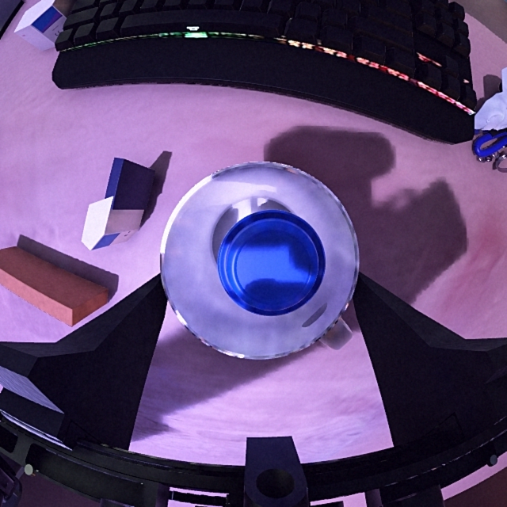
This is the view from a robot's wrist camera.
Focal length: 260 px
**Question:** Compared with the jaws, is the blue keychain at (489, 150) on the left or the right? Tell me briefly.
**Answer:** Should be right.

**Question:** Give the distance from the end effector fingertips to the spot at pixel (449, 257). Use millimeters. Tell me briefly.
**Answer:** Approximately 171 mm.

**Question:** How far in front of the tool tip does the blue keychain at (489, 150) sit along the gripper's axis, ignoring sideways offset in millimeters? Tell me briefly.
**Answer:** Approximately 81 mm.

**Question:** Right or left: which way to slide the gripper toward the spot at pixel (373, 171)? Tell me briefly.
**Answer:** Right, I think.

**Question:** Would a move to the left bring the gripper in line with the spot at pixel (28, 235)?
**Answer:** yes

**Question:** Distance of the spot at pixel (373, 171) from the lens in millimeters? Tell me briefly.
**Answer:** I'd say 163 mm.

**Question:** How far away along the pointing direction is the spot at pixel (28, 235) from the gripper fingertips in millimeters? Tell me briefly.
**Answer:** 62 mm or so.

